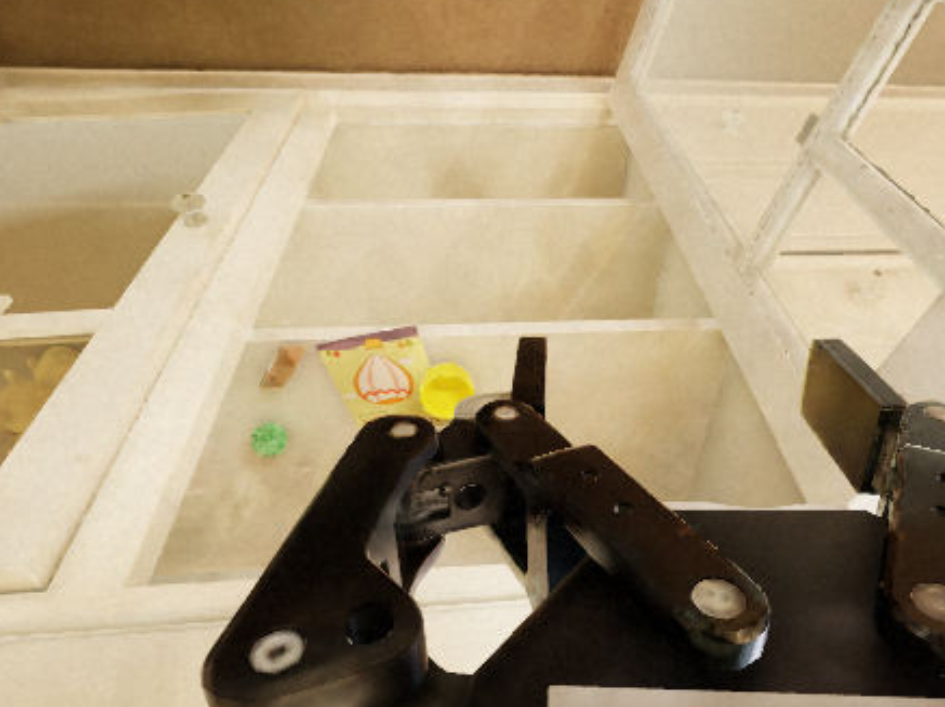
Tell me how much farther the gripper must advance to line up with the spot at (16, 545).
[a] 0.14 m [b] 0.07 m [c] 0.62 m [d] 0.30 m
a
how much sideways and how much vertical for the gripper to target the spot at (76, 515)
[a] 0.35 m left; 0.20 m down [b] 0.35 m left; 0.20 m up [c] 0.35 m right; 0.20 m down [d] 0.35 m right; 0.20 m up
a
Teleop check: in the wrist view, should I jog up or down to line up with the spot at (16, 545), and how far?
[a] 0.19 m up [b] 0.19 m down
b
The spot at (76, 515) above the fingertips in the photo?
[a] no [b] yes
a
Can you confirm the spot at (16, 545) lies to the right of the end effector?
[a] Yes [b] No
b
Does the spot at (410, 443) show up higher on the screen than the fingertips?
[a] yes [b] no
b
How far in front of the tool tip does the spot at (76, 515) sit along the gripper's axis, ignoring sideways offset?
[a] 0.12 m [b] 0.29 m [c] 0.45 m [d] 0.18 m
d
